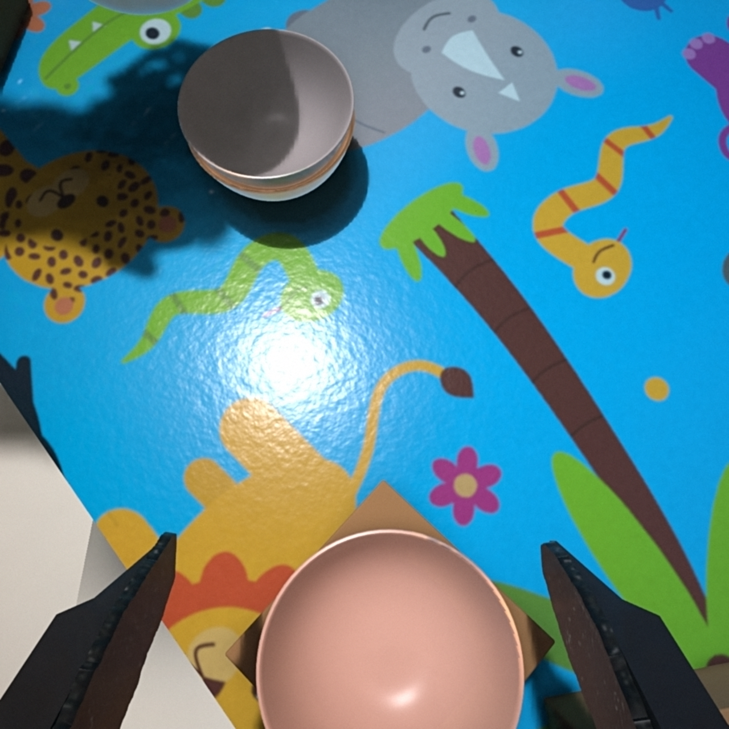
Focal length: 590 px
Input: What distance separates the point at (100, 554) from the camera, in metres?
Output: The camera is 0.470 metres from the point at (100, 554).
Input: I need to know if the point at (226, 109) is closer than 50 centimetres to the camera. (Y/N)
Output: Y
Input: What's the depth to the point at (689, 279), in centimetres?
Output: It's roughly 28.7 centimetres from the lens.
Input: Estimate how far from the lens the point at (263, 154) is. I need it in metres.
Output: Close to 0.289 metres.
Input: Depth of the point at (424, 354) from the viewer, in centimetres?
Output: Roughly 27.8 centimetres.
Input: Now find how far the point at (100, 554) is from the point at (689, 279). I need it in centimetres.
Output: About 45.7 centimetres, straight-line.
